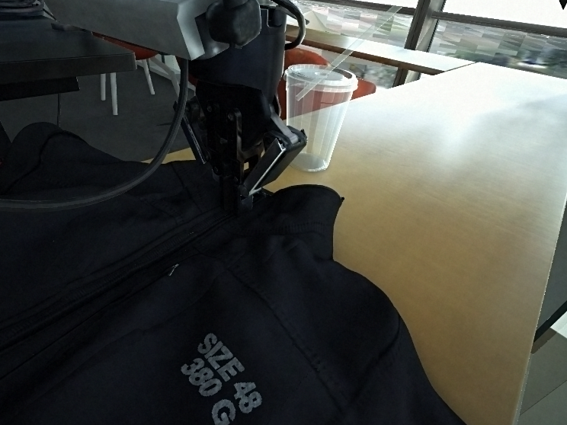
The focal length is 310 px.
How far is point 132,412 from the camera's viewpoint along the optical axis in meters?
0.165

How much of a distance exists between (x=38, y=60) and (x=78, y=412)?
1.165ft

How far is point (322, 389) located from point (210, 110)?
0.696ft

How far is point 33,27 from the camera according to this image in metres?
0.470

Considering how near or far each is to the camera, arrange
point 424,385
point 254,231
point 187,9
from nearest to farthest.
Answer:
point 187,9 → point 424,385 → point 254,231

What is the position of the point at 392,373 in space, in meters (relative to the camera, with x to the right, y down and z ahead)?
(0.063, 0.093, 0.179)

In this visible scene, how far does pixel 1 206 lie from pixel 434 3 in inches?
77.81

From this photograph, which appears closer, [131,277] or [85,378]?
[85,378]

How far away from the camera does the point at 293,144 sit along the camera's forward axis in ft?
0.756

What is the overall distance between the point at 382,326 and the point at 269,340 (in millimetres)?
71

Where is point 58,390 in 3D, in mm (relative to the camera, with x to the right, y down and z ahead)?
(-116, 91, 158)

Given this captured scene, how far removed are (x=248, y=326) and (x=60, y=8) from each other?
21.1 centimetres

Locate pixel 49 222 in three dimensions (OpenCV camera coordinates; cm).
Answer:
(-18.7, 0.8, 24.5)

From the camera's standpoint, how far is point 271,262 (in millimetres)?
224

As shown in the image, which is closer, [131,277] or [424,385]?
[424,385]

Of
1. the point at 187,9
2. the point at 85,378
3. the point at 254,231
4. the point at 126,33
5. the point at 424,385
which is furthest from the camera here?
the point at 254,231

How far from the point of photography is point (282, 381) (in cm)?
16.4

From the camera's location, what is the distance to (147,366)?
18.2 cm

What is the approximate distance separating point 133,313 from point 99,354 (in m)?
0.030

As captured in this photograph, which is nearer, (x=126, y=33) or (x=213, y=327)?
(x=126, y=33)

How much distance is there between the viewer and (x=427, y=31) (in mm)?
1636

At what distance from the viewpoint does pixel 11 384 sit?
0.561 feet

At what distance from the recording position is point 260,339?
0.179 meters
